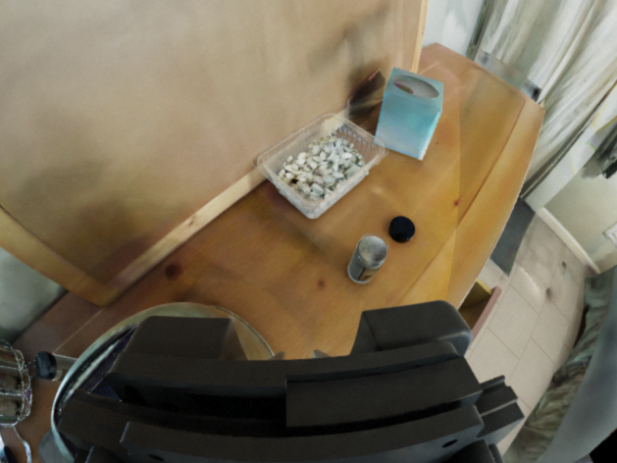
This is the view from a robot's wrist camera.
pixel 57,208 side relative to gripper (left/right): left
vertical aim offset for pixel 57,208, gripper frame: 1.9 inches up
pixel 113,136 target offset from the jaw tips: 7.8 inches to the left / 4.6 inches up / 6.5 inches forward
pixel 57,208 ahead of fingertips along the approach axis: 5.0 inches
